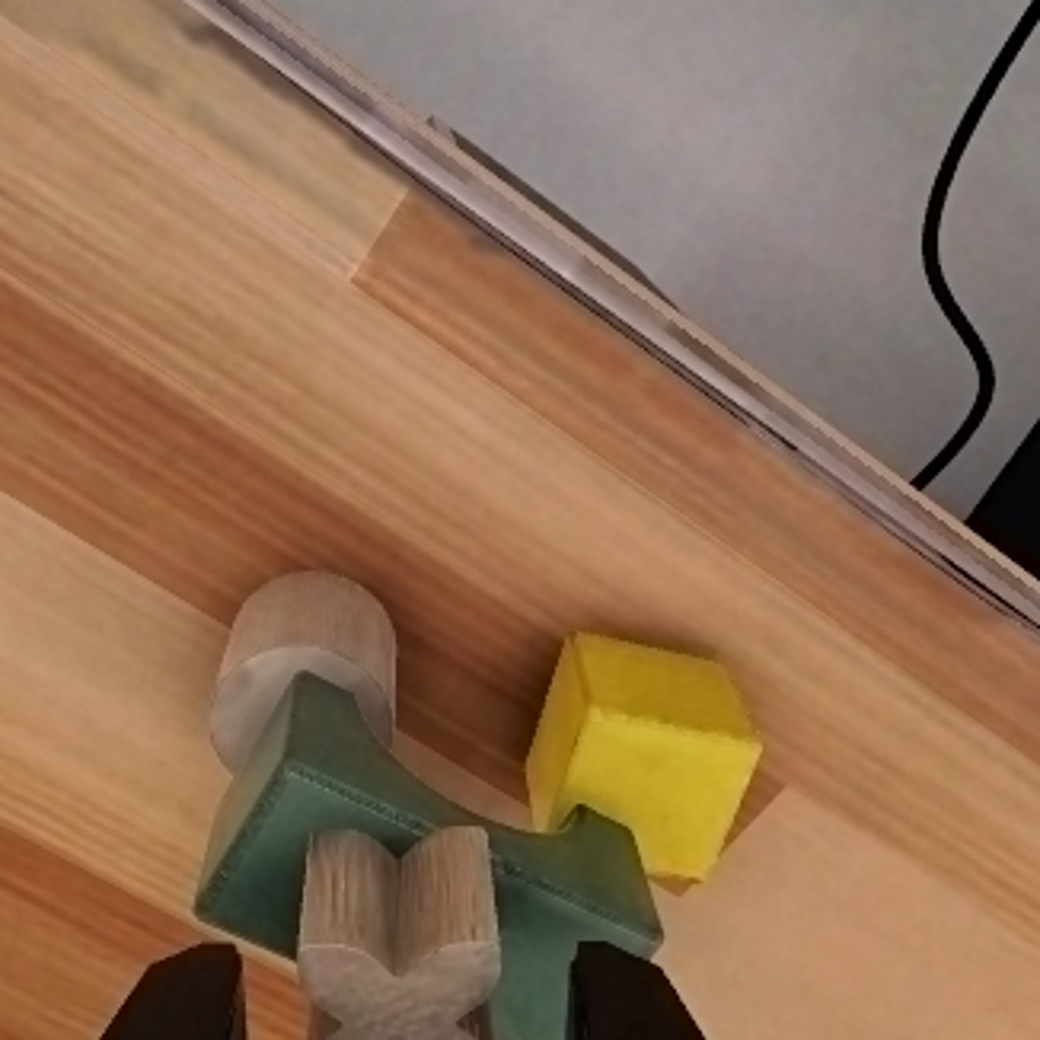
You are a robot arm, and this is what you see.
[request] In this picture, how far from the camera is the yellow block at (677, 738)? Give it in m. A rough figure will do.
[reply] 0.20 m
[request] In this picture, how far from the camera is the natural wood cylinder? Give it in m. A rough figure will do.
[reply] 0.20 m
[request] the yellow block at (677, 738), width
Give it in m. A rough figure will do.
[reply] 0.04 m
